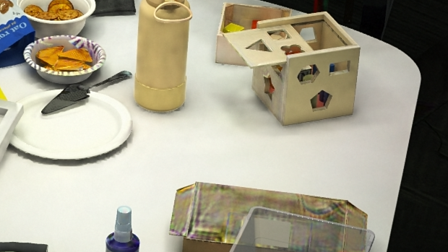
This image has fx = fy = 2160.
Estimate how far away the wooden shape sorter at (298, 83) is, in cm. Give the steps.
Real size ≈ 19.6 cm
Endpoints: (287, 17), (305, 122)
Size in pixels = √((305 − 287)² + (122 − 17)²) = 107 px
Depth = focal length × real size / size in pixels = 2160 × 19.6 / 107 = 395.7 cm
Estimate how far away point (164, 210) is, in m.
3.61
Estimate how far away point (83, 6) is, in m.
4.14
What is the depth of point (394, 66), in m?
4.06
